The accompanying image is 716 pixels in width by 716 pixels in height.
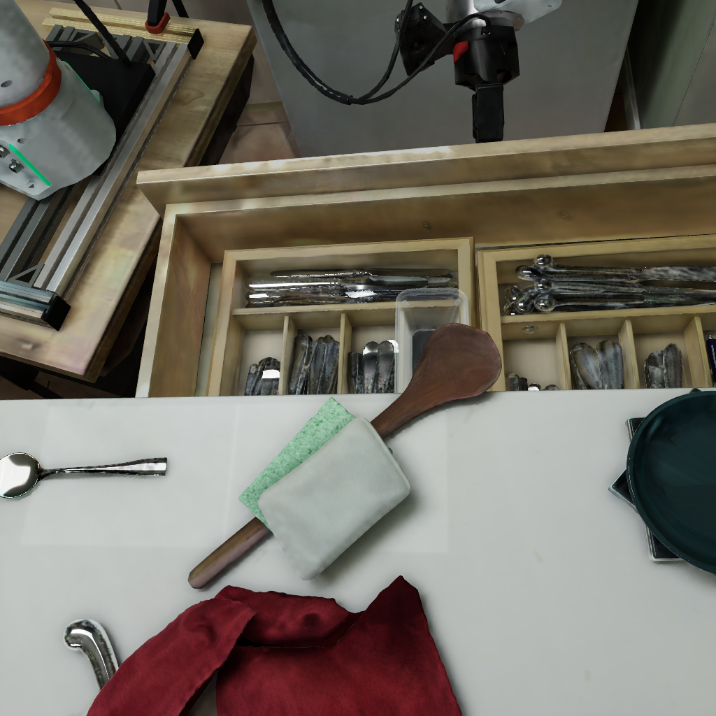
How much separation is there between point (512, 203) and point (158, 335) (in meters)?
0.413

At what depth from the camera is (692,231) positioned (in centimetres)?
76.5

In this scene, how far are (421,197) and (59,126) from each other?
1.567 ft

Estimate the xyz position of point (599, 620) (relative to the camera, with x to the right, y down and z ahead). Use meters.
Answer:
(0.167, 0.182, 0.454)

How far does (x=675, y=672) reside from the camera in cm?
43.5

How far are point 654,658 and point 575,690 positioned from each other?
0.188 feet

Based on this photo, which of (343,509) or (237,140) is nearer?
(343,509)

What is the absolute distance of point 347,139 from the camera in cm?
164.7

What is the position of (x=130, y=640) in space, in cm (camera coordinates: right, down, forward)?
(-17.4, 21.6, 50.0)

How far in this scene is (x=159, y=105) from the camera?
96.1 centimetres

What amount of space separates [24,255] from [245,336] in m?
0.339

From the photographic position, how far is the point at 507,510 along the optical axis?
491mm

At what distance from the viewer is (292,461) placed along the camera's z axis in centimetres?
50.4

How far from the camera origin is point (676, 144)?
0.649m

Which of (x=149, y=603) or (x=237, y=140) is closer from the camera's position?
(x=149, y=603)

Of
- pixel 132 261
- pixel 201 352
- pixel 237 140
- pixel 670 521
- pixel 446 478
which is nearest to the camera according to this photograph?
pixel 670 521

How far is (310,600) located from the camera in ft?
1.572
